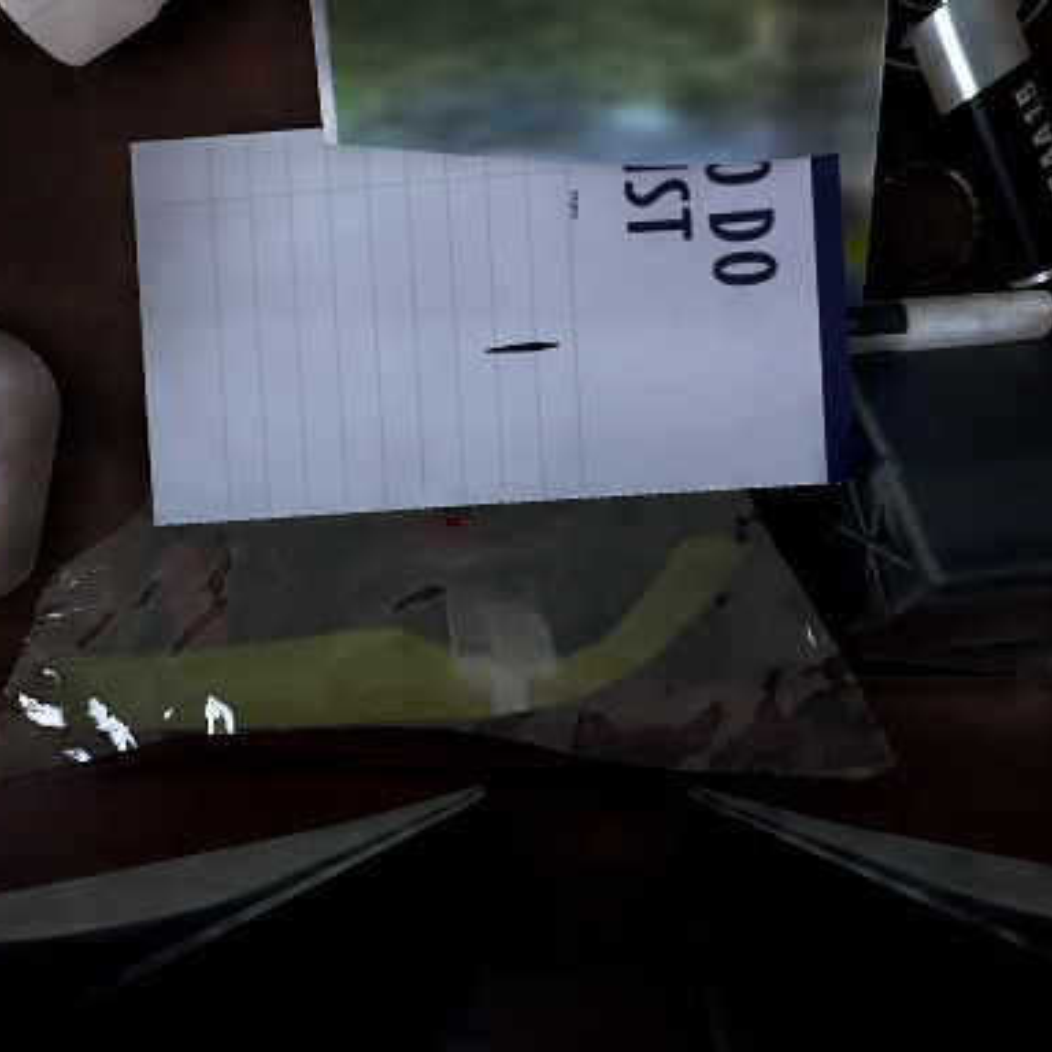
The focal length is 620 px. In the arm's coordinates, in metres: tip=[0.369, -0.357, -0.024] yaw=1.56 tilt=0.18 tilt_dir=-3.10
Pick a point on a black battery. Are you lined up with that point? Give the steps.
Black battery: at (995, 58)
Going straight down, the gripper lands at: (587, 743)
Error right in the picture ≈ 0.067 m
Error up in the picture ≈ 0.109 m
Picture right, in the arm's axes = (cos(yaw), sin(yaw)) = (cos(1.56), sin(1.56)) = (0.011, 1.000)
Picture up, in the arm's axes = (-sin(yaw), cos(yaw)) = (-1.000, 0.011)
Move = error right × picture right + error up × picture up = 0.067 × (0.011, 1.000) + 0.109 × (-1.000, 0.011) = (-0.108, 0.068) m
New position = tip + move = (0.369, -0.357) + (-0.108, 0.068) = (0.261, -0.289) m
Length of the move = √((-0.108)² + 0.068²) = 0.128 m
Lined up (within 0.02 m)? 0.128 ≥ 0.02, so no
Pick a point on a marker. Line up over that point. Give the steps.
Marker: at (1017, 319)
Going straight down, the gripper lands at: (587, 743)
Error right in the picture ≈ 0.078 m
Error up in the picture ≈ 0.069 m
Picture right, in the arm's axes = (cos(yaw), sin(yaw)) = (cos(1.56), sin(1.56)) = (0.011, 1.000)
Picture up, in the arm's axes = (-sin(yaw), cos(yaw)) = (-1.000, 0.011)
Move = error right × picture right + error up × picture up = 0.078 × (0.011, 1.000) + 0.069 × (-1.000, 0.011) = (-0.068, 0.079) m
New position = tip + move = (0.369, -0.357) + (-0.068, 0.079) = (0.301, -0.278) m
Length of the move = √((-0.068)² + 0.079²) = 0.104 m
Lined up already (within 0.02 m)? 0.104 ≥ 0.02, so no
